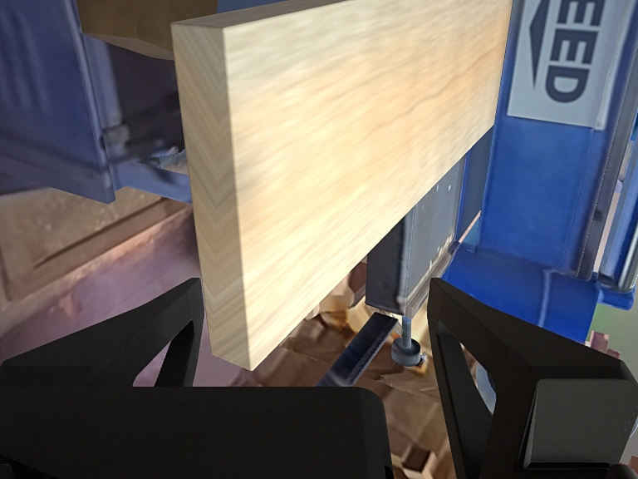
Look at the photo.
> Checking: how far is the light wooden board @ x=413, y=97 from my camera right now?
The camera is separated from the light wooden board @ x=413, y=97 by 37.0 cm.
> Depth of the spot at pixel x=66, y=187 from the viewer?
The spot at pixel x=66, y=187 sits 92.7 cm from the camera.
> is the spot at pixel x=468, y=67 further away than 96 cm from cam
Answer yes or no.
no
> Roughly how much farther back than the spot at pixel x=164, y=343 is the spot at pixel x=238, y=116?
Subtracting the depth of the spot at pixel x=164, y=343 from that of the spot at pixel x=238, y=116 gives 7.4 cm.
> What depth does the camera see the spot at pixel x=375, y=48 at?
The range from the camera to the spot at pixel x=375, y=48 is 30.2 cm.
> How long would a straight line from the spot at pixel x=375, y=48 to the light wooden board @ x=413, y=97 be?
Straight-line distance, the spot at pixel x=375, y=48 to the light wooden board @ x=413, y=97: 7.6 cm.
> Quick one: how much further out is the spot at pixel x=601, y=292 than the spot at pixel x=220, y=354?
The spot at pixel x=601, y=292 is more remote from the camera than the spot at pixel x=220, y=354 by 34.0 cm.
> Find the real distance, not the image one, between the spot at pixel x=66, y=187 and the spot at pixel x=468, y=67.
The distance separating the spot at pixel x=66, y=187 and the spot at pixel x=468, y=67 is roughly 71.2 cm.
